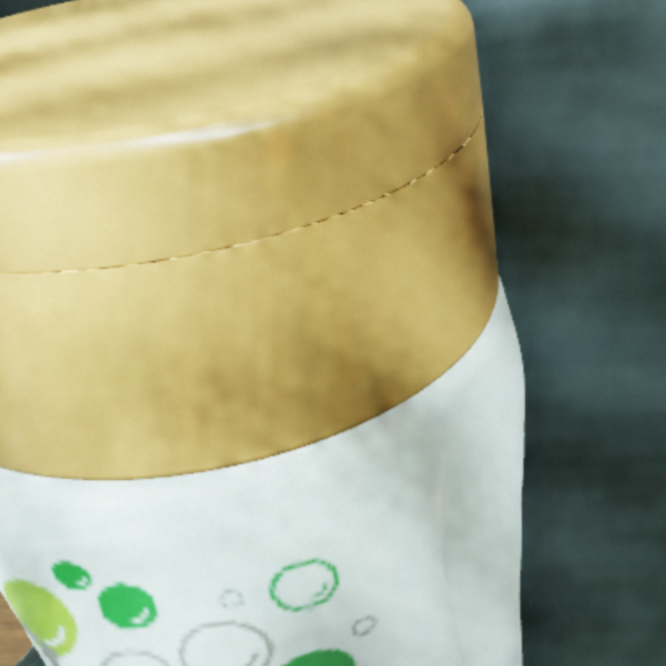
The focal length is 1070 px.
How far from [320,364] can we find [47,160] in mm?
20

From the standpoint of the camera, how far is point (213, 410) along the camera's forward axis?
66 mm

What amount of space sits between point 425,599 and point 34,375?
0.034 m

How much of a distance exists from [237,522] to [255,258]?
0.018 meters

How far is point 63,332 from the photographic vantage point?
0.210ft

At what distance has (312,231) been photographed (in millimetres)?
63

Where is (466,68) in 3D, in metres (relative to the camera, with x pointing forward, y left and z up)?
(0.071, -0.009, 0.018)

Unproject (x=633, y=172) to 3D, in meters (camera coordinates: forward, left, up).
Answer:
(0.104, -0.030, 0.016)

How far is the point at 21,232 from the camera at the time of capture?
0.061 metres

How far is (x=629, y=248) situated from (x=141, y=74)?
0.189 ft

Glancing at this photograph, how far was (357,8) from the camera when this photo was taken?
3.07 inches

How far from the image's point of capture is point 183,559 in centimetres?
7.1

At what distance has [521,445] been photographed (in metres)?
0.094

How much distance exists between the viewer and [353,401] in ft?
0.227
